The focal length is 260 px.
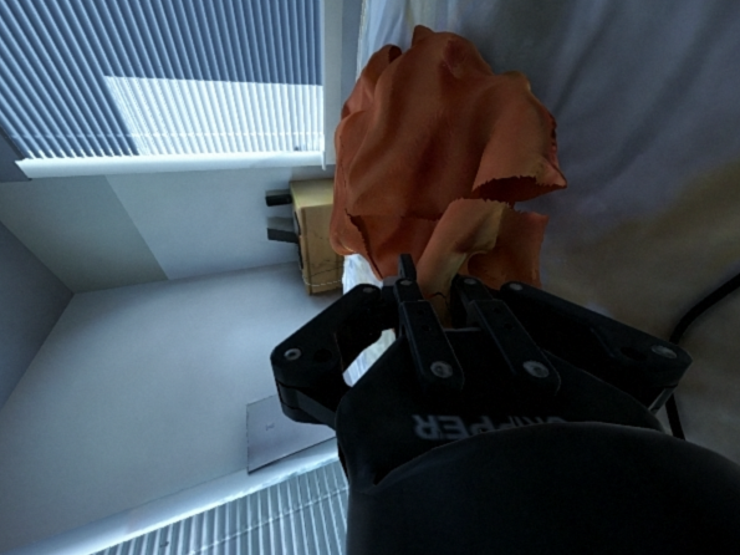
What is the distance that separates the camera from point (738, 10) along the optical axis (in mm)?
135

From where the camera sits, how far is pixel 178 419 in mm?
1420

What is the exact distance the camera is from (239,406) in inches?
59.30

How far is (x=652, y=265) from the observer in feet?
0.626

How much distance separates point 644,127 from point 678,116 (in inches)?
0.58

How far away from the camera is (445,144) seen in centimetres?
20.9

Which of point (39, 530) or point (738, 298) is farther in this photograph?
point (39, 530)

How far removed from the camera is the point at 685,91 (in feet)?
0.517

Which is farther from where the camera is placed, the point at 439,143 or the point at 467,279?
the point at 439,143

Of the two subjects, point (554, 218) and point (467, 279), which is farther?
point (554, 218)

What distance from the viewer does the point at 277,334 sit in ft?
6.205

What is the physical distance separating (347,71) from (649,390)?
2070 millimetres

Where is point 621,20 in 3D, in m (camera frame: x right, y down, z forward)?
(0.164, -0.169, 0.172)

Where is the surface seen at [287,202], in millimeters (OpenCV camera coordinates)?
(-641, -585, 1963)

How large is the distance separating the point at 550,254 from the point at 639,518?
270 millimetres

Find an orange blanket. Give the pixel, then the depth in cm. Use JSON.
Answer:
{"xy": [468, 135], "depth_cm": 20.4}

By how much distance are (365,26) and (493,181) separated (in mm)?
479

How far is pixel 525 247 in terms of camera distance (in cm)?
15.5
